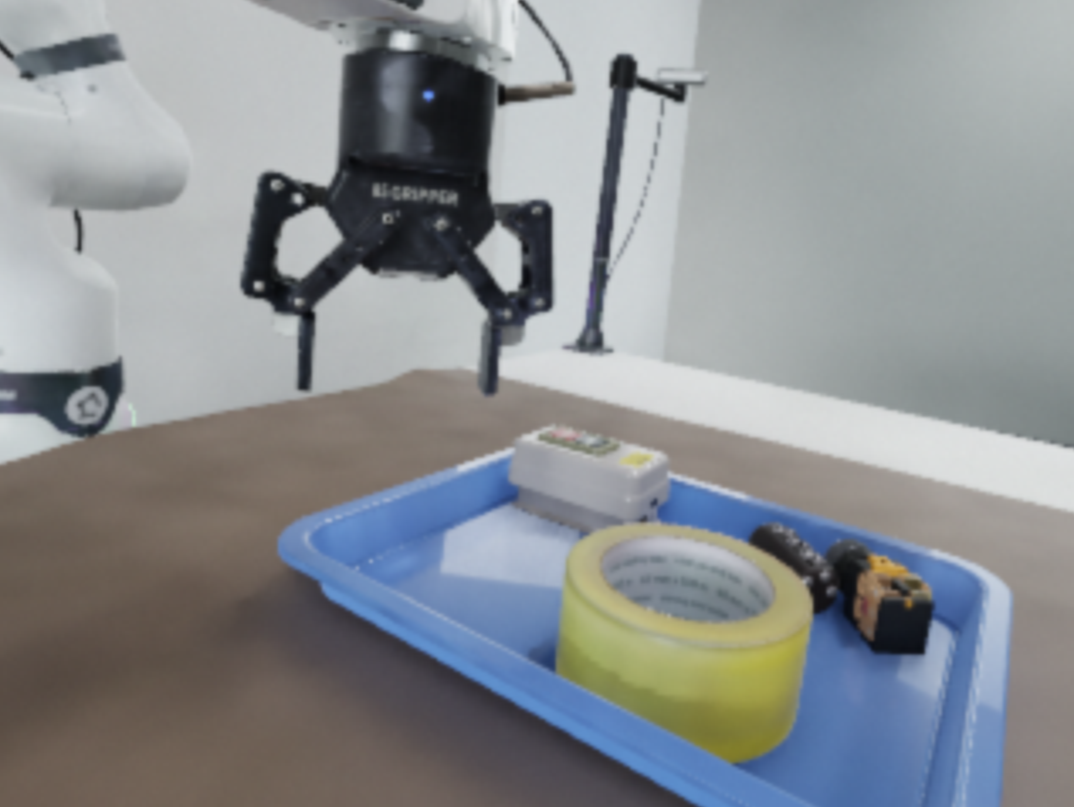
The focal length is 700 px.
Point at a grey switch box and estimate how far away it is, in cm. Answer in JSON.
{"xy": [635, 489], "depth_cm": 44.9}
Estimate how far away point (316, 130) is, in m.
1.407
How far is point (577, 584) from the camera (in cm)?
30.0
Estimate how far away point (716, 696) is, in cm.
26.7
